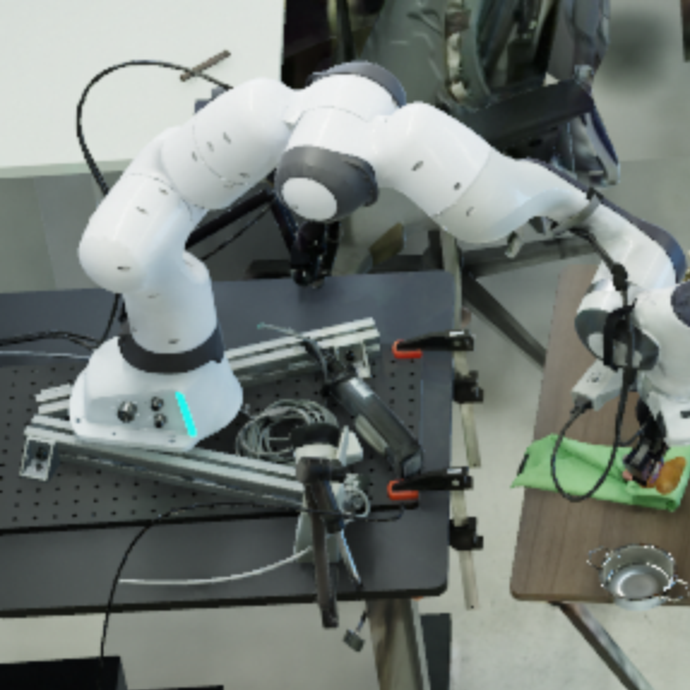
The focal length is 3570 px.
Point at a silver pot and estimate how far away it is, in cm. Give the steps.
Position in the image: (643, 563)
Edge pixels: (601, 583), (677, 569)
Apparent size = √((677 − 601)² + (583 − 569)²) = 77 px
Physical size ≈ 9.8 cm
Depth = focal length × physical size / apparent size = 3570 × 9.8 / 77 = 454.4 cm
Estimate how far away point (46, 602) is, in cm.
448.1
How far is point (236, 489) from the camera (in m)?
4.570
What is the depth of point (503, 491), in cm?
565.6
